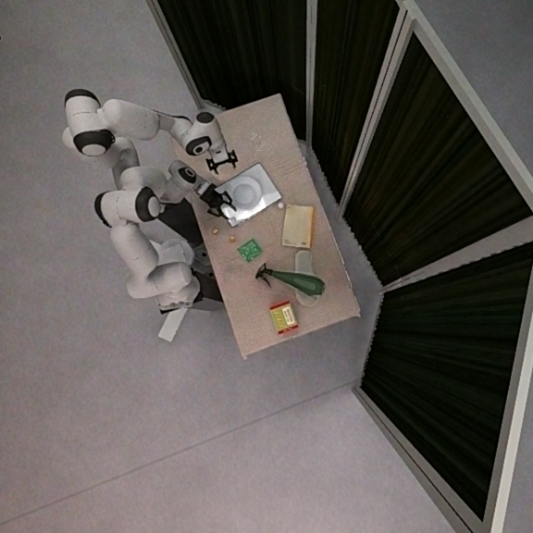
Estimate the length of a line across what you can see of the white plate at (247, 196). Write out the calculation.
Real span ≈ 17.8 cm
Edges: (238, 177), (252, 208)
Span in pixels = √((252 − 238)² + (208 − 177)²) = 34 px
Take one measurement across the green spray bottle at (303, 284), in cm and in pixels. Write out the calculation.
Real span ≈ 22.4 cm
Edges: (280, 281), (325, 287)
Span in pixels = √((325 − 280)² + (287 − 281)²) = 45 px
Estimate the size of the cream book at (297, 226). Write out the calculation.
Real span ≈ 20.9 cm
Edges: (296, 247), (300, 206)
Span in pixels = √((300 − 296)² + (247 − 206)²) = 41 px
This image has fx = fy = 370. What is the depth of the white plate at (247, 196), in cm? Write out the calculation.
Depth = focal length × real span / span in pixels = 370 × 17.8 / 34 = 193.7 cm
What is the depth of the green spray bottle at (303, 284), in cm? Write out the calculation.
Depth = focal length × real span / span in pixels = 370 × 22.4 / 45 = 184.2 cm
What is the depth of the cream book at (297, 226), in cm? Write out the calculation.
Depth = focal length × real span / span in pixels = 370 × 20.9 / 41 = 188.6 cm
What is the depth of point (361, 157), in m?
1.58
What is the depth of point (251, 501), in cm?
231.2
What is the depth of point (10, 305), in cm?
251.1
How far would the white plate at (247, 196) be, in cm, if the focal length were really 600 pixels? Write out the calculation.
Depth = focal length × real span / span in pixels = 600 × 17.8 / 34 = 314.1 cm
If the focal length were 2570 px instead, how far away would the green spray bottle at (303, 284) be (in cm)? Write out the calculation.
Depth = focal length × real span / span in pixels = 2570 × 22.4 / 45 = 1279.3 cm
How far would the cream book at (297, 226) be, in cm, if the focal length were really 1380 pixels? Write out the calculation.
Depth = focal length × real span / span in pixels = 1380 × 20.9 / 41 = 703.5 cm
